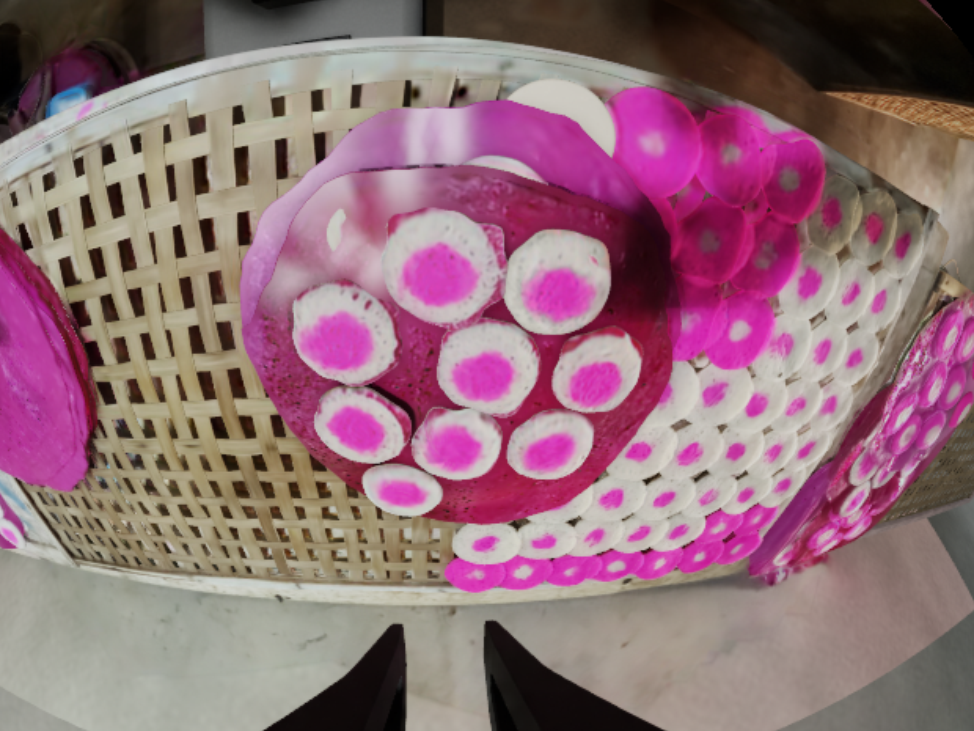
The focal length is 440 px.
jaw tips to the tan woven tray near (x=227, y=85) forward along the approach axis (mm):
166
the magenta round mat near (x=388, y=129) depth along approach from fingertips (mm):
189
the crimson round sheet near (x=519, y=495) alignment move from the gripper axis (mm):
85 right; 96 down
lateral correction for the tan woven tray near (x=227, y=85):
left
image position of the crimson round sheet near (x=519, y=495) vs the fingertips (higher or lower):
higher
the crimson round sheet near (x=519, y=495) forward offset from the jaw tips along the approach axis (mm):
324
